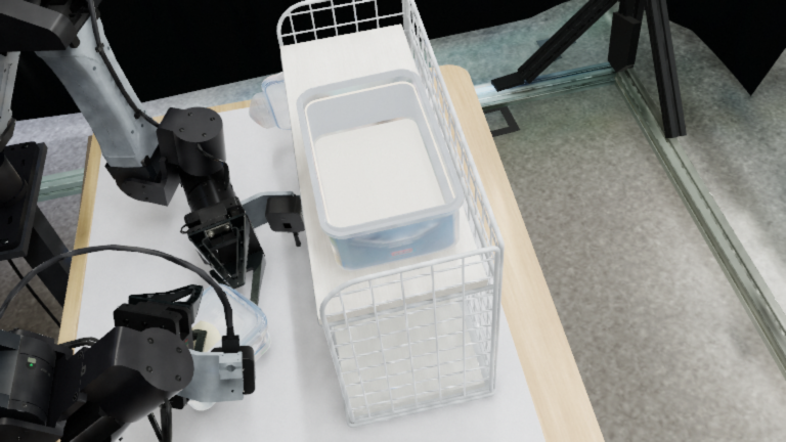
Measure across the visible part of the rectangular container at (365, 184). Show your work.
Actual span ~ 12.2 cm
Edges: (312, 184), (449, 153)
Apparent span = sqrt((449 - 312)**2 + (184 - 153)**2) = 140 px
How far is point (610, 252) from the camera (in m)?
1.624
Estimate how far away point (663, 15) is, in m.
1.702
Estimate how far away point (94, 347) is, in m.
0.599
